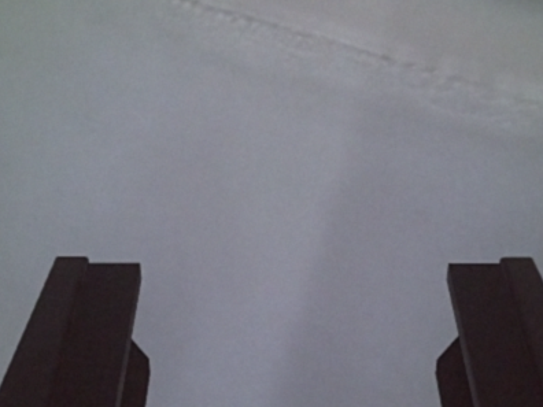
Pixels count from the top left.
Input: Tell me how far into the scene pixel (524,129) sits, measured from the camera. (in centimetres) Tell me briefly.
Output: Somewhere near 27cm.
Input: what's the gap in depth from pixel (487,289) to pixel (251,119)
(in centimetres) Answer in a sentence.
Output: The gap is 13cm.
Input: Along the viewing direction, how far away is pixel (402,80) (centimetres)? Tell me briefly.
Output: 27cm or so.
Input: Hey, which is nearer the camera, pixel (76,282) or pixel (303,173)? Tell me briefly.
Output: Should be pixel (76,282).
Input: How far back from the lens is pixel (488,51) (centimetres)? Answer in a sentence.
Output: The camera is 27cm from pixel (488,51).
